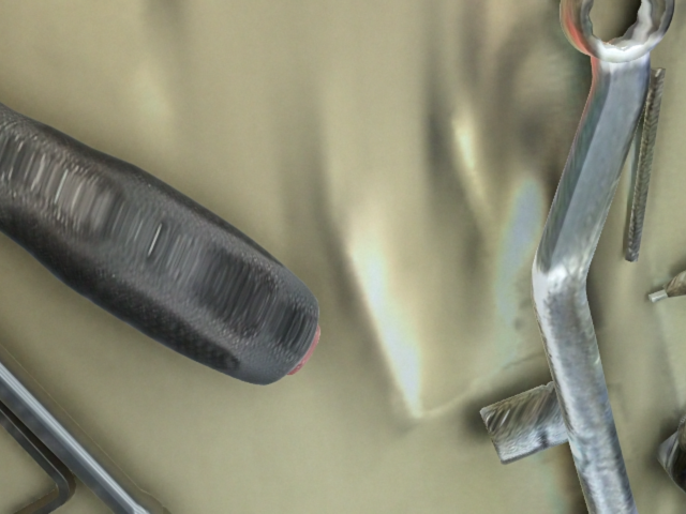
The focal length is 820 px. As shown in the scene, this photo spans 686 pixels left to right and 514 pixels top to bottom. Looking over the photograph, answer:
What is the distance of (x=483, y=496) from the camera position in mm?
239

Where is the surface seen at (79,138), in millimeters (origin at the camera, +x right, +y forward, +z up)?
(-60, 186, 27)

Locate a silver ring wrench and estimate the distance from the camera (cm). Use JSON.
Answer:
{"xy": [611, 96], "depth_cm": 17.8}

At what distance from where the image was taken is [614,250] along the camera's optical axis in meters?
0.208

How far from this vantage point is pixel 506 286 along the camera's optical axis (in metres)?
0.210

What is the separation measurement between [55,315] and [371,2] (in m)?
0.108

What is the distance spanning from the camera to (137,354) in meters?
0.211

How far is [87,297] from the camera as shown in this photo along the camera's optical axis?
0.575ft

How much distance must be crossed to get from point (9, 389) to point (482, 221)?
12.3 cm

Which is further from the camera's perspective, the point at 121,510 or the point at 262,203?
the point at 121,510

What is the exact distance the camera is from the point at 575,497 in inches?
9.52

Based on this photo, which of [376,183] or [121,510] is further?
[121,510]

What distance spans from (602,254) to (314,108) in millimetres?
82

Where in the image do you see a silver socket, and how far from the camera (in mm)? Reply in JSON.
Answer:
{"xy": [541, 417], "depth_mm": 210}

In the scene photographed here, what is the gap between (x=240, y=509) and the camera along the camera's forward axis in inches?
9.23

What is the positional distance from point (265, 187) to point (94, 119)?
4.2 centimetres

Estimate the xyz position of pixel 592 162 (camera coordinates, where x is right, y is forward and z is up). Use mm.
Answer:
(54, 180, 21)

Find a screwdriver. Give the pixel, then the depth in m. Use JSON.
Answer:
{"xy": [69, 183], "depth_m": 0.165}

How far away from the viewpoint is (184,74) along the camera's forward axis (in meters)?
0.182

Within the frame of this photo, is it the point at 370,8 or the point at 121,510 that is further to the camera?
the point at 121,510
